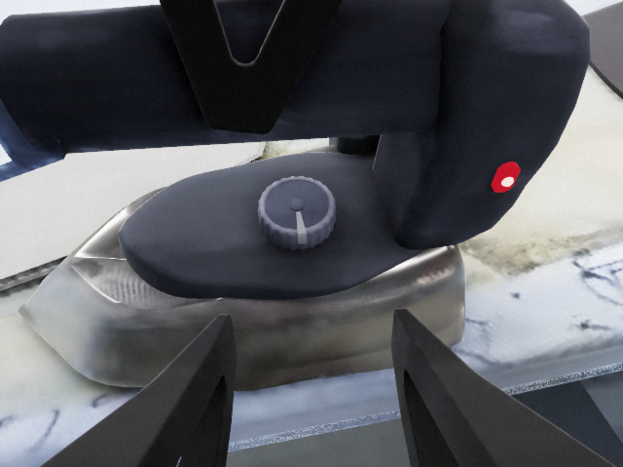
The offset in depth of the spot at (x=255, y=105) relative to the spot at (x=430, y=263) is -0.053 m.
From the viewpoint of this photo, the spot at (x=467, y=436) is 0.062 m away.
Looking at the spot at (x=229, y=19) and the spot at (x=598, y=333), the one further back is the spot at (x=598, y=333).
